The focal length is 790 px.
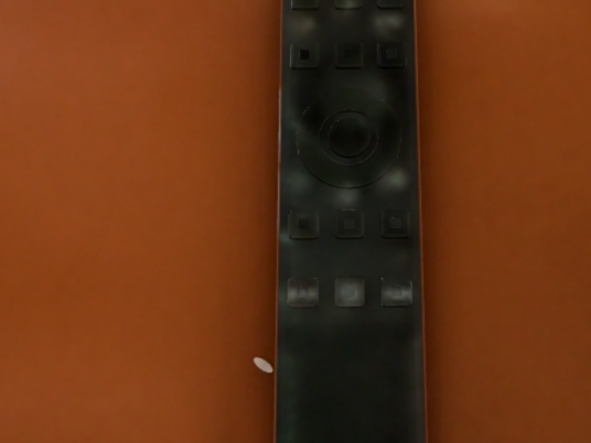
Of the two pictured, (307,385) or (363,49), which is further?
(363,49)

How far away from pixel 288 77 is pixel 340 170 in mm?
27

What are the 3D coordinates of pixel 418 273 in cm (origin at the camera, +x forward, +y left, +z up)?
(17.9, -2.8, -1.2)

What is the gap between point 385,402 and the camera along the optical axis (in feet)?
0.564

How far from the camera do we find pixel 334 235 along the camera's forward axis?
0.182 metres

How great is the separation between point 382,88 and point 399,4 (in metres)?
0.022

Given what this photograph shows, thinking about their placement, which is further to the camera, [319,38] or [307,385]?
[319,38]

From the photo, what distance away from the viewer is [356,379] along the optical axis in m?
0.174

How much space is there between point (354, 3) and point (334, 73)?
0.019 metres

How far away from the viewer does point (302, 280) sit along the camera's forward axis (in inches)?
7.07

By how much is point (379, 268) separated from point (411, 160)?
27mm

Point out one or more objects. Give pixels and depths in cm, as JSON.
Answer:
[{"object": "black remote control", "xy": [353, 222], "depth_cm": 18.2}]

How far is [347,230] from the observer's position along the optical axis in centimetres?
18.2

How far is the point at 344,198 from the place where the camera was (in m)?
0.185

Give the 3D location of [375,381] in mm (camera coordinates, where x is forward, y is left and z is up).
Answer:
(173, -18, -36)

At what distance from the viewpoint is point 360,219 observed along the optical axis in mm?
182

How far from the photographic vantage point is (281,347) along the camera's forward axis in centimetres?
17.7
